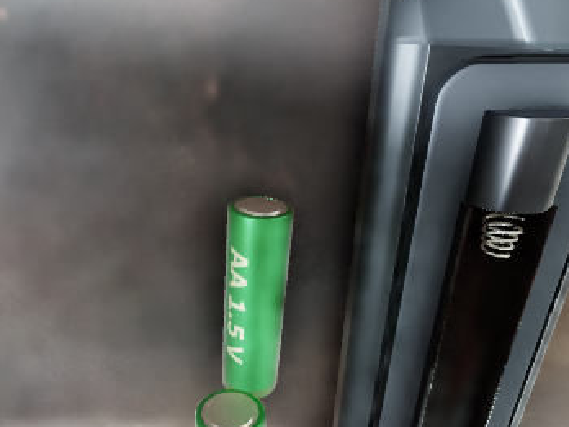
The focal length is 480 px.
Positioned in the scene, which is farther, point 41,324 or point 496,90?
point 41,324

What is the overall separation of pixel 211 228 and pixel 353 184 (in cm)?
3.4

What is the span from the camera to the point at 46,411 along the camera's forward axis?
0.130m

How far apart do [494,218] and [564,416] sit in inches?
3.19

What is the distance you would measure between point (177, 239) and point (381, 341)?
5.3cm

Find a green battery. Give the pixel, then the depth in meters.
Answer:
(244, 365), 0.111 meters

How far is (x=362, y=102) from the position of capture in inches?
4.15

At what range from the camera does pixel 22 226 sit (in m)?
0.109

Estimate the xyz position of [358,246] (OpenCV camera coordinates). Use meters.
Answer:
(0.016, 0.008, 0.108)

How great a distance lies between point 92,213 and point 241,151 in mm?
37

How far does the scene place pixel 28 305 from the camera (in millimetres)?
117

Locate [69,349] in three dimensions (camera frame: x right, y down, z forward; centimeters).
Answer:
(-5.8, 3.7, 12.2)

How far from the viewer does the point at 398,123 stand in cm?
9.5

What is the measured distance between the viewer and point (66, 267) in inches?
4.48

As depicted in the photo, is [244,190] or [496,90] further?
[244,190]

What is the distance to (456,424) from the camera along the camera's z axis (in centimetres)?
12.3

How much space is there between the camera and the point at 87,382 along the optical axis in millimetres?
127
